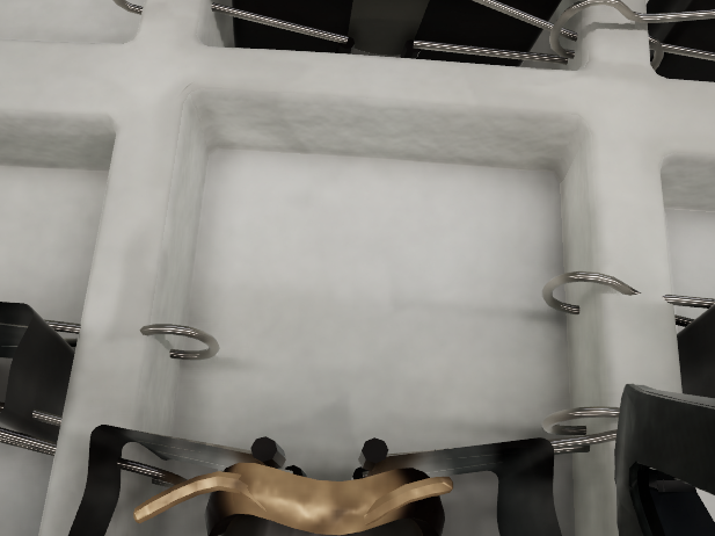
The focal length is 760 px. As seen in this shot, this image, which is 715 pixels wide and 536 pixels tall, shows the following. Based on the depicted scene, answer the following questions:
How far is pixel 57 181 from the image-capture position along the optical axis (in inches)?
7.47

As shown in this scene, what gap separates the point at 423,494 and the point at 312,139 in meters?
0.10

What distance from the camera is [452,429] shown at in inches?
6.59

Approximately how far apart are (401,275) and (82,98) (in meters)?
0.08

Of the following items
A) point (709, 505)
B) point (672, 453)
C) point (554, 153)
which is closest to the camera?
point (672, 453)

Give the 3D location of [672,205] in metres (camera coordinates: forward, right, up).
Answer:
(0.187, 0.077, 0.015)

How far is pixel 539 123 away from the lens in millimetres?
173

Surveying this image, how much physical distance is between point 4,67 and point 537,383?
0.14 meters

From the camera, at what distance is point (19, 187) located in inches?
7.44

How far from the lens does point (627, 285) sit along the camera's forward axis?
0.500 feet

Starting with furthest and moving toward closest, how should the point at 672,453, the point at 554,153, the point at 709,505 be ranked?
the point at 554,153 → the point at 709,505 → the point at 672,453

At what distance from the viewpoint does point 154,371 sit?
152mm

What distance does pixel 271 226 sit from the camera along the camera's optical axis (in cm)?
18.5

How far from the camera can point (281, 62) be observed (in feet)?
0.57

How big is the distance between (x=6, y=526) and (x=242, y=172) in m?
0.10

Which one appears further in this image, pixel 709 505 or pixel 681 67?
pixel 681 67

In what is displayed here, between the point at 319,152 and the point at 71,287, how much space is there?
68mm

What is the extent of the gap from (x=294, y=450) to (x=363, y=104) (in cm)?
7.9

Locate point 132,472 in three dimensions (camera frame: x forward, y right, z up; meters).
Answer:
(0.141, -0.042, -0.038)

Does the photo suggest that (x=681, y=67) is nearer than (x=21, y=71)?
No

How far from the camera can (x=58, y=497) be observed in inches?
5.39

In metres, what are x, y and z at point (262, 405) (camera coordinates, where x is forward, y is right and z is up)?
(0.169, -0.021, -0.031)

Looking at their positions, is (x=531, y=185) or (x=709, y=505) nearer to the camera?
(x=709, y=505)
